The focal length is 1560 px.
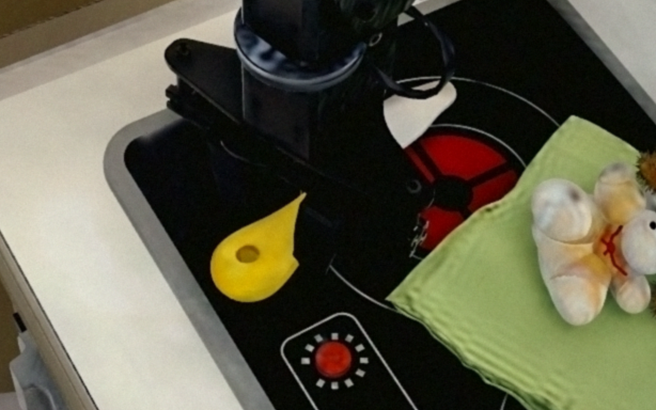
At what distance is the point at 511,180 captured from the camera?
0.568 metres

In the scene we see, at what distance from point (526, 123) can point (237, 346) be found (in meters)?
0.142

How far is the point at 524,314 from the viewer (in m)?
0.528

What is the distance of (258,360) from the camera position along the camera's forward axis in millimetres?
524

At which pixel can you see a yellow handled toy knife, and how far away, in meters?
(259, 257), 0.529 meters

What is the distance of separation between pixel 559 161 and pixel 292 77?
0.149 m

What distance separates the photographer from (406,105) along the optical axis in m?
0.582

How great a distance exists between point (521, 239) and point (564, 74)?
0.084 meters

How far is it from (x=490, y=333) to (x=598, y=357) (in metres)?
0.037

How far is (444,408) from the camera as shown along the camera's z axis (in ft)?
1.692

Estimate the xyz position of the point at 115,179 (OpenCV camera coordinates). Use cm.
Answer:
(-7.6, -0.9, 56.2)

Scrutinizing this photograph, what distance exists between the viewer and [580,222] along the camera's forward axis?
0.504m

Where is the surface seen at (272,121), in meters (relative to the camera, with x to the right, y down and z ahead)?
(-0.017, -0.026, 0.484)

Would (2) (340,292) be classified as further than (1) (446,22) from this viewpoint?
No

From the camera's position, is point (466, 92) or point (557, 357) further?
point (466, 92)

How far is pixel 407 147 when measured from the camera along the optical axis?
574 mm

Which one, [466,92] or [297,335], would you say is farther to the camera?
[466,92]

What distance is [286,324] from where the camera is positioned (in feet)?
1.744
